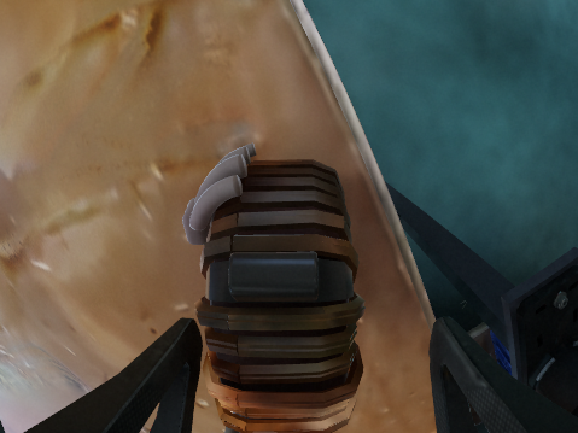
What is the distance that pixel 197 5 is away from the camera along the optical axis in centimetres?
15.2

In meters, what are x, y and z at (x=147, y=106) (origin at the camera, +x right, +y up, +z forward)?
(-0.083, 0.062, 0.170)

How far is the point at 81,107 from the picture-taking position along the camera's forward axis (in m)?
0.171

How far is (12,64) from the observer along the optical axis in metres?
0.161

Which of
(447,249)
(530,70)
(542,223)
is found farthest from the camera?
(542,223)

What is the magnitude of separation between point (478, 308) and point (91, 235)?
40.0cm

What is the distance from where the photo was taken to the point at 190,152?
0.178 metres

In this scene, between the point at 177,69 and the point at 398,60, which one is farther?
the point at 398,60

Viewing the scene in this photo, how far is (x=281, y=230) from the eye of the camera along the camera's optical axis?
0.089 meters

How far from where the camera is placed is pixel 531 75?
31.74 inches

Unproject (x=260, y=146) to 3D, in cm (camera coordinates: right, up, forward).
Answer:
(-1.6, 3.8, 17.6)

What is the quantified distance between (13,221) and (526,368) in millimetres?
431

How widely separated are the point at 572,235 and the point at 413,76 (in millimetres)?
944

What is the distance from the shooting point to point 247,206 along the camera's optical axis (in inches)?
3.70

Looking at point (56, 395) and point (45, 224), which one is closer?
point (45, 224)

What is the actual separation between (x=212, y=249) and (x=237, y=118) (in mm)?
106

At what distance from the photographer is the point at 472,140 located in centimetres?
88.5

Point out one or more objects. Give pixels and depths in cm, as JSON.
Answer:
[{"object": "toroid", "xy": [302, 353], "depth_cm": 7.7}]
